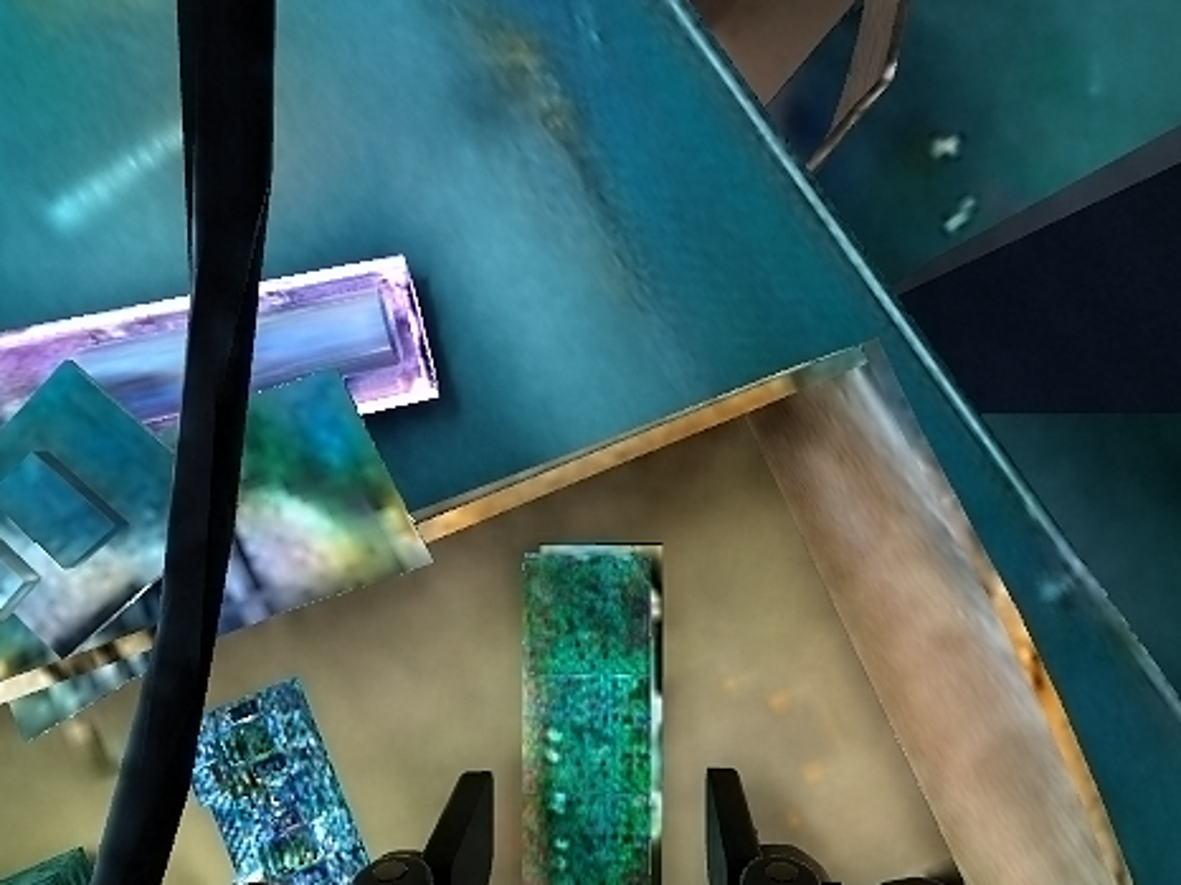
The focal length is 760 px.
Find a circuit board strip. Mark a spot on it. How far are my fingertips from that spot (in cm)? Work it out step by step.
Where the fingertips would meet: pixel (599, 809), depth ≈ 16.6 cm
Circuit board strip: pixel (594, 604), depth ≈ 18.4 cm
Ahead = object depth − fingertip depth = 18.4 − 16.6 = 1.8 cm
Right of the fingertips ≈ -0.2 cm
Down from the fingertips ≈ -3.9 cm
Distance = √(ahead² + right² + down²) = √(1.8² + (-0.2)² + (-3.9)²) = 4.3 cm
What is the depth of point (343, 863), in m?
0.19
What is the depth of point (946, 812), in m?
0.18
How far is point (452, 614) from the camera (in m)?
0.19
